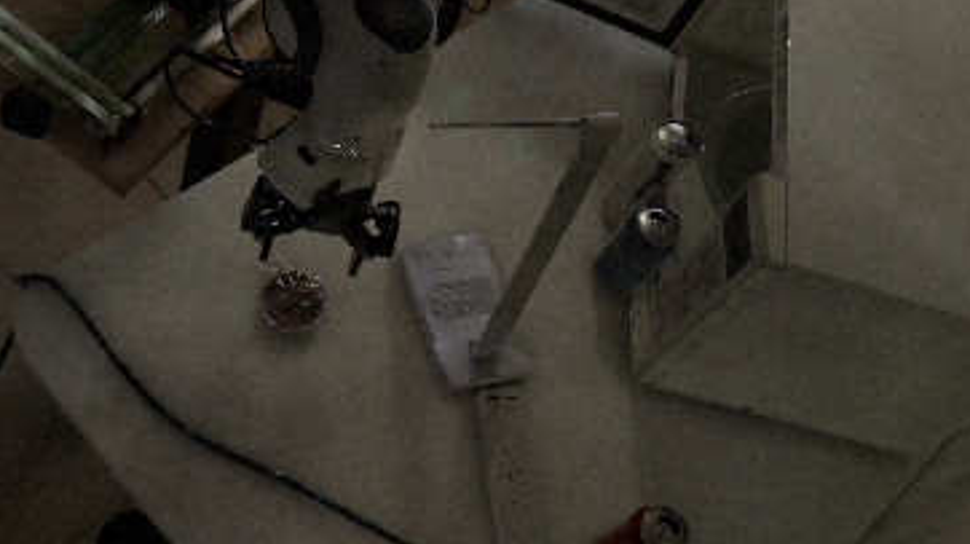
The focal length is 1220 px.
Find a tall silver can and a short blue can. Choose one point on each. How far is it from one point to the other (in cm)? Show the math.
Tall silver can: at (660, 148), depth ≈ 138.7 cm
Short blue can: at (622, 253), depth ≈ 140.1 cm
Offset across the image ≈ 12.4 cm
Depth offset = 140.1 − 138.7 = 1.4 cm
Straight-line distance = √(offset across the image² + depth offset²) = √(12.4² + 1.4²) = 12.5 cm
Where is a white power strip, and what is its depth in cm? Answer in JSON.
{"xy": [521, 534], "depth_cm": 127.4}
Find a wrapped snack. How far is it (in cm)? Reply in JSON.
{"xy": [277, 296], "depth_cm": 129.3}
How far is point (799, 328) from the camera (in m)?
1.255
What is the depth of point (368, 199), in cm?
114.0
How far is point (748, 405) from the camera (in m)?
1.425
